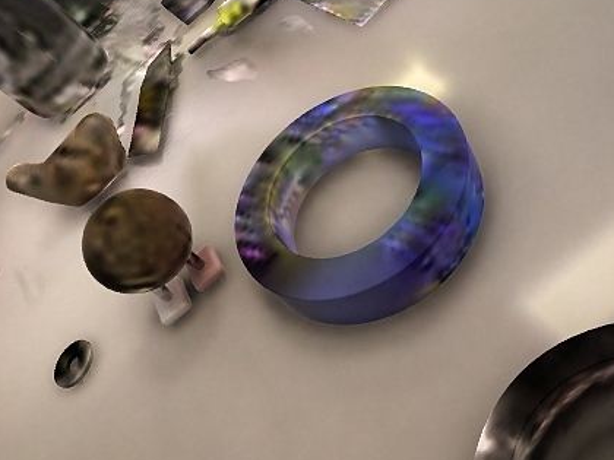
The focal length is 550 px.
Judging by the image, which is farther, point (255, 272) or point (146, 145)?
point (146, 145)

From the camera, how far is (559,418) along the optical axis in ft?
0.480

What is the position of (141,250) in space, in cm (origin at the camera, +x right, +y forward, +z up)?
(-7.1, 23.5, -0.8)

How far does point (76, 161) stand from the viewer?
1.147 ft

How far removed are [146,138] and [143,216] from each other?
0.158m

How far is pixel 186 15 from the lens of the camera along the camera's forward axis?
461 millimetres

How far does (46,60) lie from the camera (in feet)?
1.482

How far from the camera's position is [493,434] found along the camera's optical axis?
0.135 meters

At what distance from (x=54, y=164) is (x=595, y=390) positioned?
328 mm

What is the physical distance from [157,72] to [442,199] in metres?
0.298

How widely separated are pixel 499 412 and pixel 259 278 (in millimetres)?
122

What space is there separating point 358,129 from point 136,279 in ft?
0.408

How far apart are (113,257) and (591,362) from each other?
181 mm

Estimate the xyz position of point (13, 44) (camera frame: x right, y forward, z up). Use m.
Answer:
(-0.239, 0.433, 0.151)

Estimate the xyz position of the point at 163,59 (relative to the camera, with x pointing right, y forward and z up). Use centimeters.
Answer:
(-11.7, 43.5, 13.9)

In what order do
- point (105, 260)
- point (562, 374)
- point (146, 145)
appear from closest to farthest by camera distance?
point (562, 374) < point (105, 260) < point (146, 145)

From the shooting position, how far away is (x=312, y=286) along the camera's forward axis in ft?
0.720

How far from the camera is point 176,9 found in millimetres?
477

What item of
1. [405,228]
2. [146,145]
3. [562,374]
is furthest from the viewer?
[146,145]

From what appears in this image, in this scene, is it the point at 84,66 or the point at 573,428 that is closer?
the point at 573,428

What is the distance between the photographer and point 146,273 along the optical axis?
0.787ft

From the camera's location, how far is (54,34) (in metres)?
0.451

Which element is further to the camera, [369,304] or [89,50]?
[89,50]
